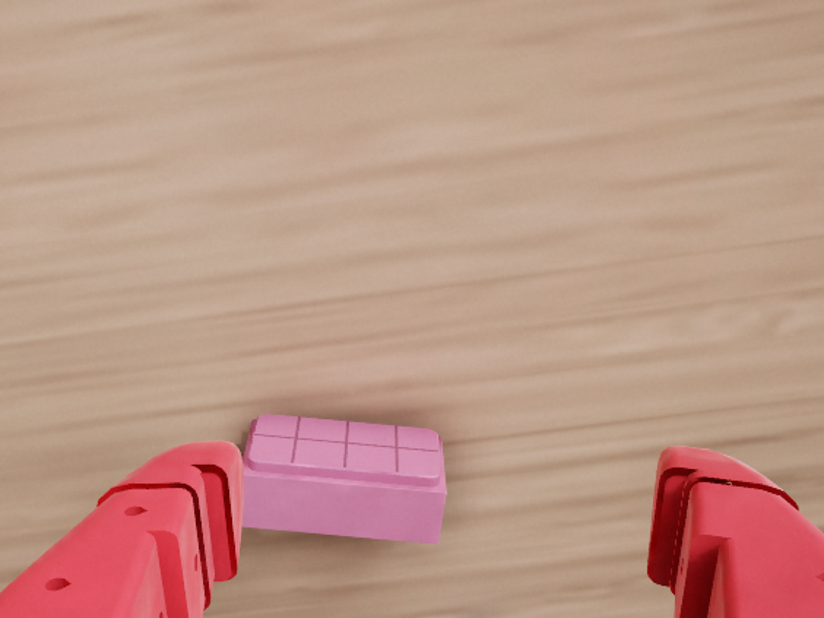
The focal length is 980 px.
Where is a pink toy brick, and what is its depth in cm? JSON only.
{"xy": [304, 465], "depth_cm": 14.5}
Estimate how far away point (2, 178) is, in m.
0.140
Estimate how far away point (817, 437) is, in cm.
16.1
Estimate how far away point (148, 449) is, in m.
0.161
